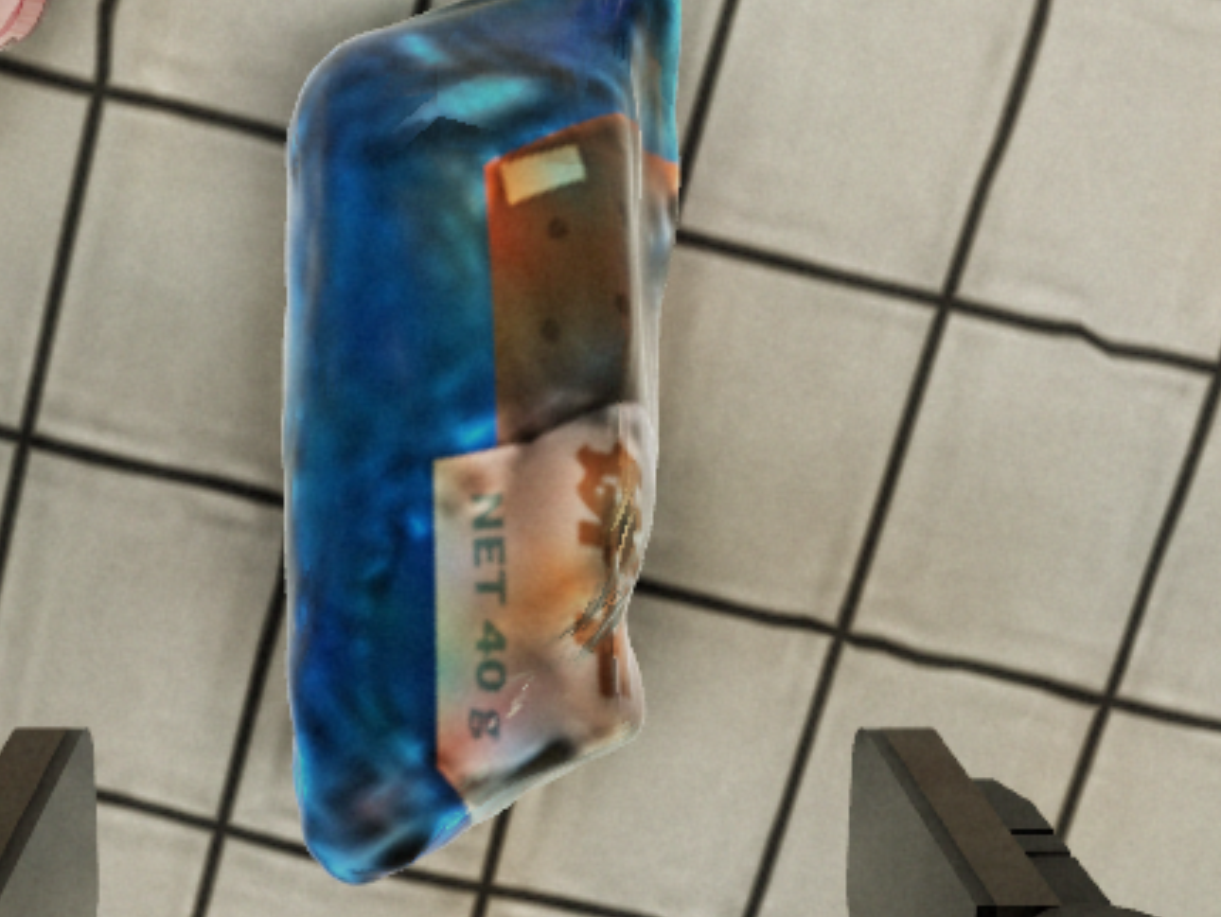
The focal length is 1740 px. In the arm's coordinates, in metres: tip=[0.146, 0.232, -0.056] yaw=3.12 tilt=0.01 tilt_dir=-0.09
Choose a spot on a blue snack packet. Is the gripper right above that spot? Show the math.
Blue snack packet: pixel (467, 146)
Where the gripper would land: (469, 697)
Error right in the image ~ 0.000 m
Error up in the image ~ 0.063 m
Image right, in the arm's axes = (cos(yaw), sin(yaw)) = (cos(3.12), sin(3.12)) = (-1.000, 0.022)
Image up, in the arm's axes = (-sin(yaw), cos(yaw)) = (-0.022, -1.000)
Move = error right * image right + error up * image up = 0.000 * (-1.000, 0.022) + 0.063 * (-0.022, -1.000) = (-0.001, -0.063) m
Target = tip + move = (0.146, 0.232) + (-0.001, -0.063) = (0.145, 0.169) m
Distance to move = sqrt((-0.001)**2 + (-0.063)**2) = 0.063 m
Lined up (within 0.02 m)? 0.063 >= 0.02, so no
